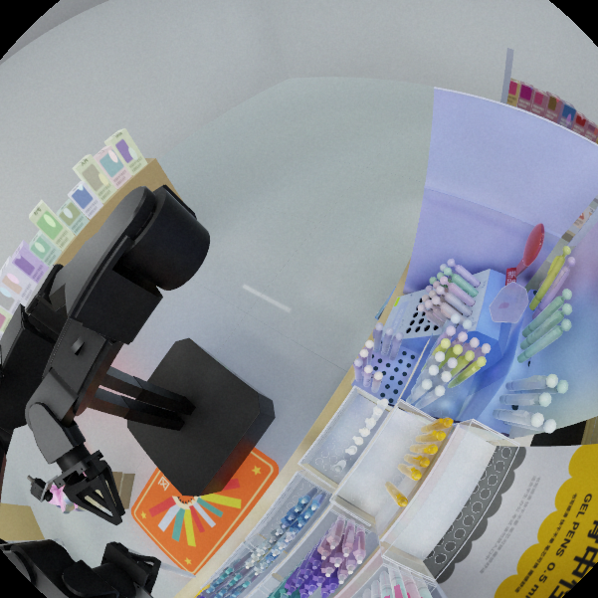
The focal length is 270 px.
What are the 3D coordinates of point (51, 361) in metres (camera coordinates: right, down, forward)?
(-0.334, 0.081, 0.246)

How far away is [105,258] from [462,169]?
0.43 m

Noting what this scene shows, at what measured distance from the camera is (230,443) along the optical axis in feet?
3.19

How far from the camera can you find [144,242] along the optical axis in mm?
240

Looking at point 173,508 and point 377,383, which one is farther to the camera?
point 173,508

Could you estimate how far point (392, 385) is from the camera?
0.44 metres

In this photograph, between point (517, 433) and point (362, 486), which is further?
point (362, 486)

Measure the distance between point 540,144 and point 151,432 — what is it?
5.077 feet

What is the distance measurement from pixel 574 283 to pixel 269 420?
1.20 meters

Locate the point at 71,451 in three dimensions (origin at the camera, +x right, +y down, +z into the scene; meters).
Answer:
(-0.307, 0.201, 0.226)

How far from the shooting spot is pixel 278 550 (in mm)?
258

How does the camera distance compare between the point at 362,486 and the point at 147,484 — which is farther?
the point at 147,484

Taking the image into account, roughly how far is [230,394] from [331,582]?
97.9cm

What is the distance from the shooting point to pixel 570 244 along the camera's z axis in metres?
0.23

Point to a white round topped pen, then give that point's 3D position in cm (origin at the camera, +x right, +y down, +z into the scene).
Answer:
[504, 415], at (21.5, 12.1, 20.5)

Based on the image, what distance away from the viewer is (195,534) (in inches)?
37.46

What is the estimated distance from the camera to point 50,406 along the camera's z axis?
0.760 ft

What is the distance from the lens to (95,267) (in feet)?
0.72
